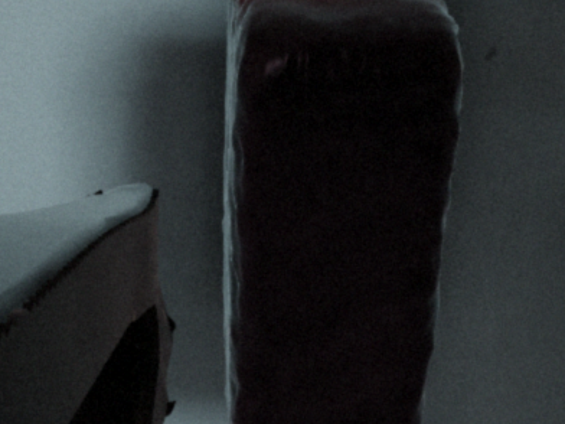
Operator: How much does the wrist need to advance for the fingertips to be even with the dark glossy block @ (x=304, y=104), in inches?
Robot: roughly 0.5 in
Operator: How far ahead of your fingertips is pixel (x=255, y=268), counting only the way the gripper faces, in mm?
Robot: roughly 14 mm
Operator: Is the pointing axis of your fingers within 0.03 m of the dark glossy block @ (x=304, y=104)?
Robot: yes
